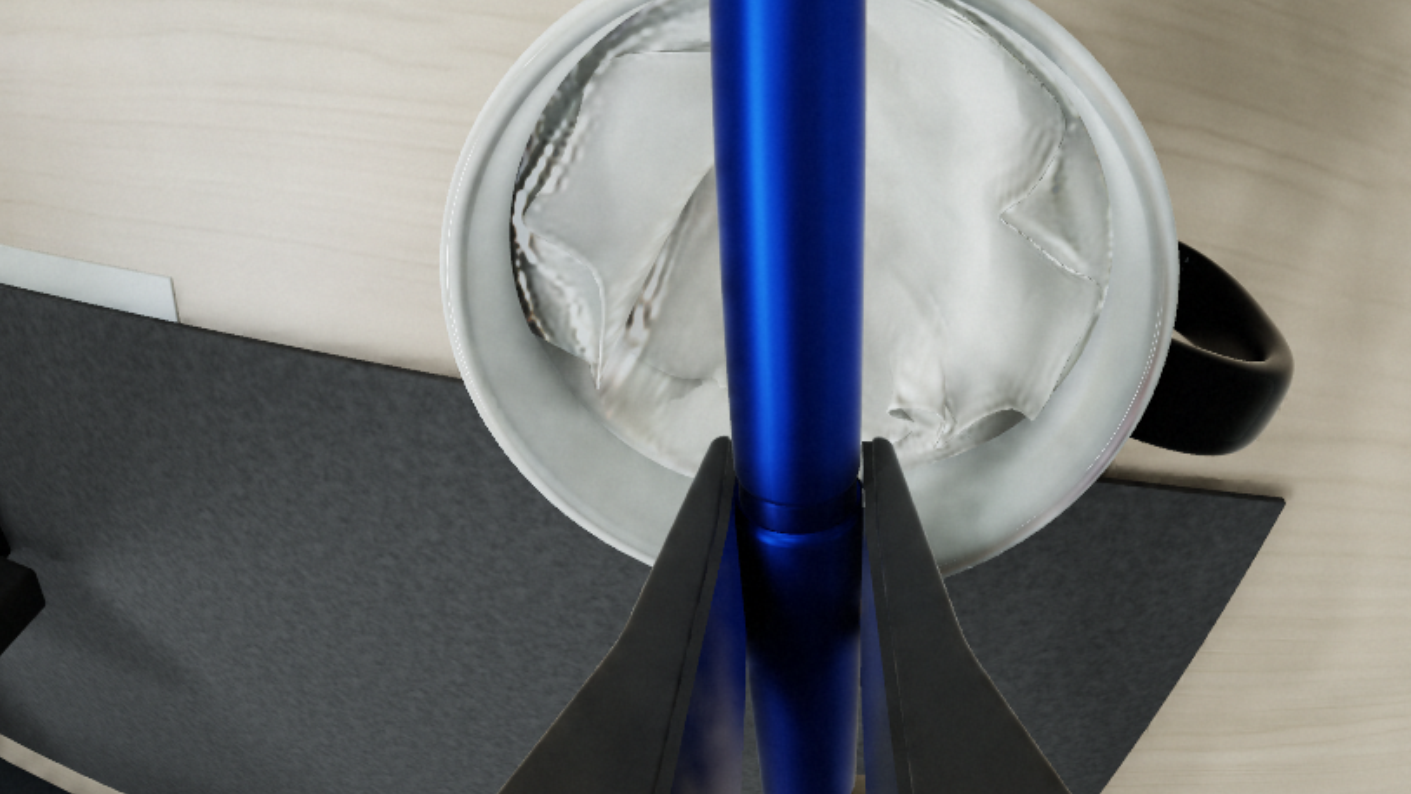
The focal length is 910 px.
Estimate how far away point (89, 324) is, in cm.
19.3
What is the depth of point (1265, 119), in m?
0.175
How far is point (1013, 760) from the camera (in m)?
0.059
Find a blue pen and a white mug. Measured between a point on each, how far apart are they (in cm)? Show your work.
Blue pen: at (793, 433), depth ~ 7.7 cm
White mug: at (1078, 440), depth ~ 11.0 cm
Difference across the image ~ 3.4 cm
Depth difference = 11.0 - 7.7 = 3.3 cm
Straight-line distance = sqrt(difference across the image**2 + depth difference**2) = sqrt(3.4**2 + 3.3**2) = 4.7 cm
